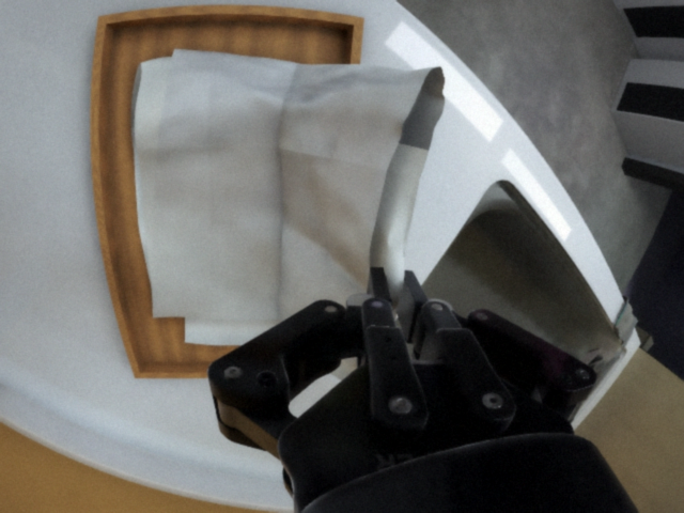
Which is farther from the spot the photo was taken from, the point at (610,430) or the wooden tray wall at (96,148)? the point at (610,430)
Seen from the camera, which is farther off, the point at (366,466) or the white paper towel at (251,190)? the white paper towel at (251,190)
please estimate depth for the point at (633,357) approximately 0.730 m
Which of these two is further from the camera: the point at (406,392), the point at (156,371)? the point at (156,371)
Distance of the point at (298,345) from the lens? approximately 0.102 m
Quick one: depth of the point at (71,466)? approximately 0.256 m
